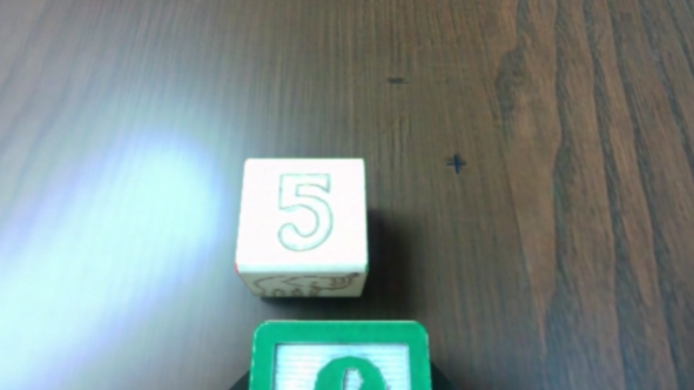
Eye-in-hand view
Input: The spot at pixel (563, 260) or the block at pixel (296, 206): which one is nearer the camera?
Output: the block at pixel (296, 206)
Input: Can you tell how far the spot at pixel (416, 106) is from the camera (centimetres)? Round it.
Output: About 15 centimetres.
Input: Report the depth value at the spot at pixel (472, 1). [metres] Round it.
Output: 0.17 metres or so.
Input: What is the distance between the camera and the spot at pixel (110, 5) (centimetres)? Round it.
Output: I'd estimate 17 centimetres.
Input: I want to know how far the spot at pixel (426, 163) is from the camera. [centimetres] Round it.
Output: 14 centimetres, roughly.
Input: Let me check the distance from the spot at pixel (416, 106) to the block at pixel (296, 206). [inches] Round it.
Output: I'd say 3 inches.
